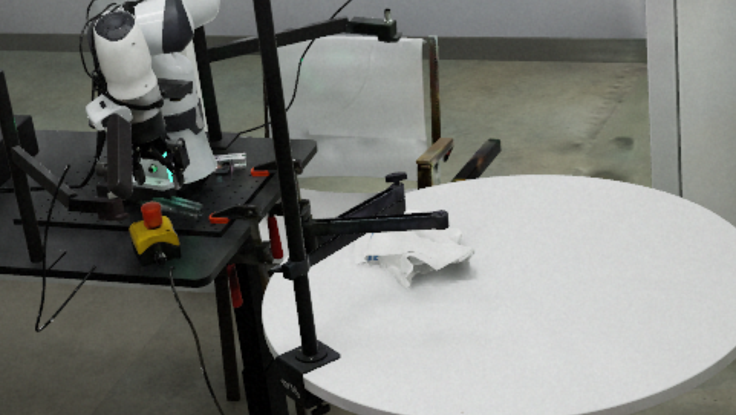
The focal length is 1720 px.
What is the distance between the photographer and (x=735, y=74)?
12.996ft

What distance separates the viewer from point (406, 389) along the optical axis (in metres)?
2.812

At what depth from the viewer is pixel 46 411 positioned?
420.5 centimetres

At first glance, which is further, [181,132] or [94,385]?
[94,385]

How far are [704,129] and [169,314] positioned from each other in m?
1.504

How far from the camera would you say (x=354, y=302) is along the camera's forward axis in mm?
3092

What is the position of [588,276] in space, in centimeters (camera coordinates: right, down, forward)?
(39.5, 12.3, 309.2)

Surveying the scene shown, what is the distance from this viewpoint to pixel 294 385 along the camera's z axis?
9.547 ft

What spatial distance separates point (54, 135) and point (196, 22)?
2.198 ft

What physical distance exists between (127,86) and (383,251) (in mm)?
589

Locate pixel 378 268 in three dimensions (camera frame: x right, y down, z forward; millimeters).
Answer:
(20, 114, 3198)

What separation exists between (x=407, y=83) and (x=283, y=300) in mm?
1114

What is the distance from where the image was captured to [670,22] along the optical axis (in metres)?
3.949

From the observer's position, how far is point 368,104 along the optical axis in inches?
163.68

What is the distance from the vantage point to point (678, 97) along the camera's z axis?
13.354 ft

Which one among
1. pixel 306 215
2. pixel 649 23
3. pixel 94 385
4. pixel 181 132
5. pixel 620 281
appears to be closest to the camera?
pixel 306 215

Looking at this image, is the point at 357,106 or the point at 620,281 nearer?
the point at 620,281
